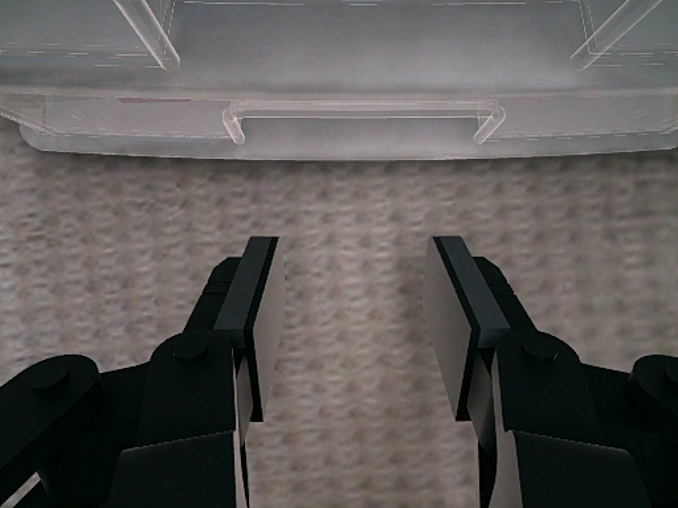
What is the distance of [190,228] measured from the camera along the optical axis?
15.6cm

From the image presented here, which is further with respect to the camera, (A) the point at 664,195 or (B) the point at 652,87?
(A) the point at 664,195

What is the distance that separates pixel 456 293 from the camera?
8.7 centimetres

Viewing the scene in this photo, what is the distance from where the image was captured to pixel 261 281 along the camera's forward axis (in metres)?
0.091

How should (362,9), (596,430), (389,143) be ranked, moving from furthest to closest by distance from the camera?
(389,143) > (362,9) > (596,430)

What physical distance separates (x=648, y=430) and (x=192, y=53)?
9.5cm

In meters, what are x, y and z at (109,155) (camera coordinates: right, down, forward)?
(-0.076, -0.033, 0.156)

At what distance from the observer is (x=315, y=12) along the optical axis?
0.087 m

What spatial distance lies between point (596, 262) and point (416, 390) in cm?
7.3

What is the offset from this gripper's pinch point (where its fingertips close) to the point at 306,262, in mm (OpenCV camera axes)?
(-15, -4, 45)

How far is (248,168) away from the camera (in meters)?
0.156

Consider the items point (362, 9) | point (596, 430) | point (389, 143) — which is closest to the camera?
point (596, 430)

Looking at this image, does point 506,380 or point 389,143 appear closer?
point 506,380

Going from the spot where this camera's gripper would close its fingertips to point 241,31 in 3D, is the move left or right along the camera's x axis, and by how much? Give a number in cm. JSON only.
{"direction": "left", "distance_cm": 2.2}

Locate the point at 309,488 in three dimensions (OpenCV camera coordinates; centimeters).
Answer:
(-1.0, 7.8, 15.6)

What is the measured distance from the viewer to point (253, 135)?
0.148m

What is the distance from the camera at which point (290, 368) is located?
15.6 cm

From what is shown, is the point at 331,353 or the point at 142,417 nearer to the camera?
the point at 142,417

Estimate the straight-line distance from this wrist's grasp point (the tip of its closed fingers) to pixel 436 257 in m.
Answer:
0.020

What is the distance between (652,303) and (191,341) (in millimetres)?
151

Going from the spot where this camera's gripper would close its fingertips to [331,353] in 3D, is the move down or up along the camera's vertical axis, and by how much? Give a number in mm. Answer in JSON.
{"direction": "down", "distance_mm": 26}

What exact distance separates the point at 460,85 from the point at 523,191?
7.8 centimetres

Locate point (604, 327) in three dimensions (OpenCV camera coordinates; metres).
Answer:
(0.087, 0.024, 0.155)

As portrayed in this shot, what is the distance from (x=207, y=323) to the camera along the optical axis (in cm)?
8.6

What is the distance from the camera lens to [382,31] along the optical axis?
87mm

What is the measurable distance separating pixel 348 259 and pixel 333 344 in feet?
0.094

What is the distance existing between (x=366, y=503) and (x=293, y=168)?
0.372ft
